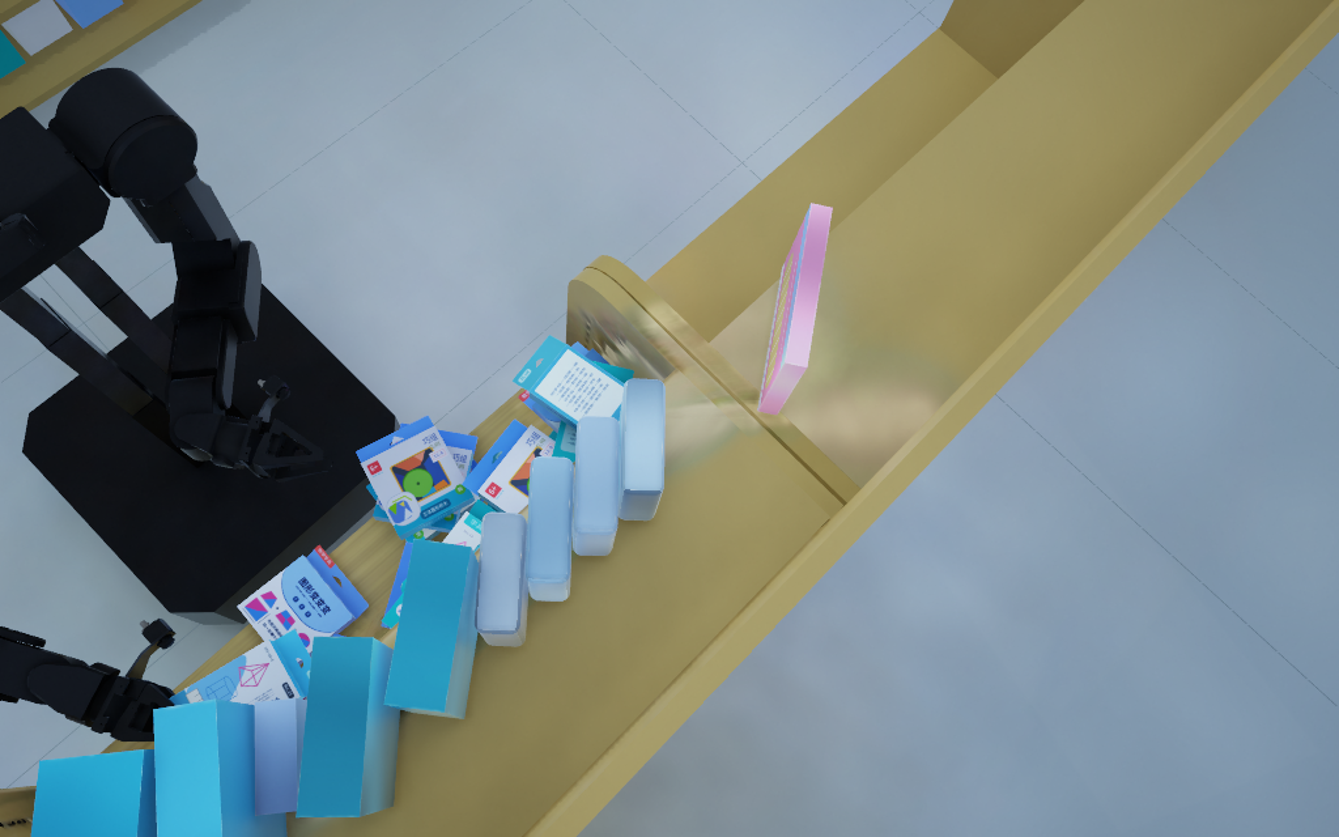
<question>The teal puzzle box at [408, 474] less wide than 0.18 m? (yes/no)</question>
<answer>Yes</answer>
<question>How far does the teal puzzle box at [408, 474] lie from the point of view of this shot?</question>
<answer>Approximately 1.43 m</answer>
